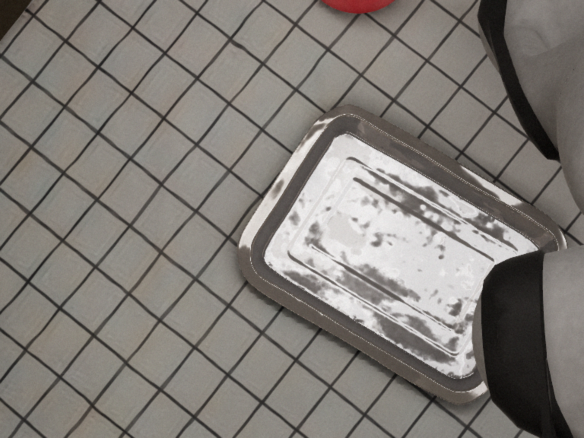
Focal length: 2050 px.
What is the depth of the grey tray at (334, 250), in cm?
181.8
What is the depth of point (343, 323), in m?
1.789
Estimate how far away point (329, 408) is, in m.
1.788
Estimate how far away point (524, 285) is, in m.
1.193
